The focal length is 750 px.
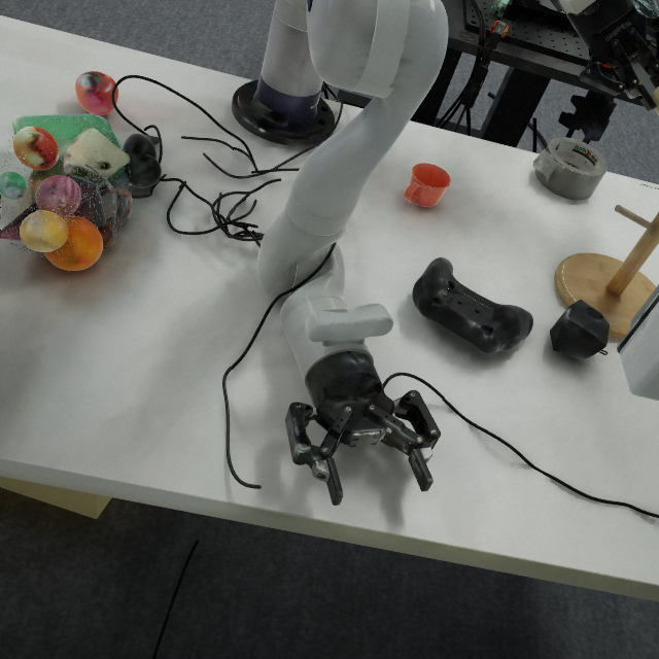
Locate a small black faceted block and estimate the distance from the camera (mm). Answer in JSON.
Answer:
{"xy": [568, 339], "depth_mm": 917}

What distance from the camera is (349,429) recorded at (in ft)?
2.379

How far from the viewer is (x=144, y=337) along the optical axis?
0.808 meters

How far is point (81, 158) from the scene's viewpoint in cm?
86.6

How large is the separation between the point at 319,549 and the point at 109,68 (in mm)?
964

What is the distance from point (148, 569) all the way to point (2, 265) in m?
0.762

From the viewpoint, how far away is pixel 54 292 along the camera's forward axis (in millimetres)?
820

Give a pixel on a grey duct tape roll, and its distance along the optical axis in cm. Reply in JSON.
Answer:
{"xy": [573, 159], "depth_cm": 123.8}

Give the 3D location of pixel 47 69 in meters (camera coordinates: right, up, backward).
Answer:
(-0.415, 0.384, -1.101)

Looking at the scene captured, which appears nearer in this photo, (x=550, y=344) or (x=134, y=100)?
(x=550, y=344)

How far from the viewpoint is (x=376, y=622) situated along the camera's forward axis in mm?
1421

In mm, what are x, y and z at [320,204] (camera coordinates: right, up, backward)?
(-9, 127, -759)

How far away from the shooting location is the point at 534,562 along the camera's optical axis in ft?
2.407

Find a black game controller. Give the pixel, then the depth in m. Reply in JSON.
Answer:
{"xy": [435, 285], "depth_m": 0.898}

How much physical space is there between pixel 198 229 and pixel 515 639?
1044mm

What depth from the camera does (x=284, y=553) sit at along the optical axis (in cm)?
147.1

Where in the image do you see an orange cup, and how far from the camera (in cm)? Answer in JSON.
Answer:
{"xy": [430, 192], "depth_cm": 105.8}

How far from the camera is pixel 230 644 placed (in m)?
1.332

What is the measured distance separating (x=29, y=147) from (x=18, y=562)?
83.4 centimetres

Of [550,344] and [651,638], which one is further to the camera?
[651,638]

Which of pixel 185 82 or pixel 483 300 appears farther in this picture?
pixel 185 82
